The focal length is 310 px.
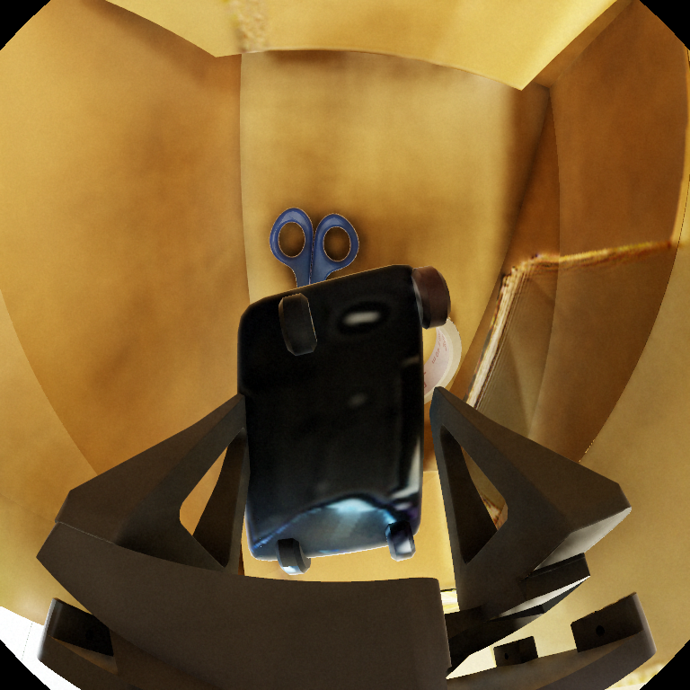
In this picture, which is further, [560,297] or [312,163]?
[312,163]

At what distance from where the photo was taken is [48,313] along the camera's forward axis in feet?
0.204

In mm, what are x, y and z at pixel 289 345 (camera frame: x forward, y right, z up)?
(99, -18, 0)

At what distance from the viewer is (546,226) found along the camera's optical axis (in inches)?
5.54

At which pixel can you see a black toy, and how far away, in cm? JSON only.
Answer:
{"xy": [347, 351], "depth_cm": 10.3}

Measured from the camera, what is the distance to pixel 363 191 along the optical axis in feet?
0.544

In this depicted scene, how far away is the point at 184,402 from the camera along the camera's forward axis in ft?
0.461

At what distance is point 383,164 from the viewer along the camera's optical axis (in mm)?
157

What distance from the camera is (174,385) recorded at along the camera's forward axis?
0.432ft

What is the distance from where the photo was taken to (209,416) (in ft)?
0.276

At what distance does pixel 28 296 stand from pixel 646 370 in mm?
166

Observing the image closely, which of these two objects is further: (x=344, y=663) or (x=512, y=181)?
(x=512, y=181)

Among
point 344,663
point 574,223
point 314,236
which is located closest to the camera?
point 344,663

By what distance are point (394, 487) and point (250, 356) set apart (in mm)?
69

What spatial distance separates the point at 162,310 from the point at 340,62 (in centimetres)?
16.1

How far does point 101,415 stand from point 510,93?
0.861 ft

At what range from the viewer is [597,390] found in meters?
0.077

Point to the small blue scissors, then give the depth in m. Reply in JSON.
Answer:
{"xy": [322, 272], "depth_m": 0.186}

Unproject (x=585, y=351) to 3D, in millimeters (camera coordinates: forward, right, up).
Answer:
(91, 88, -2)
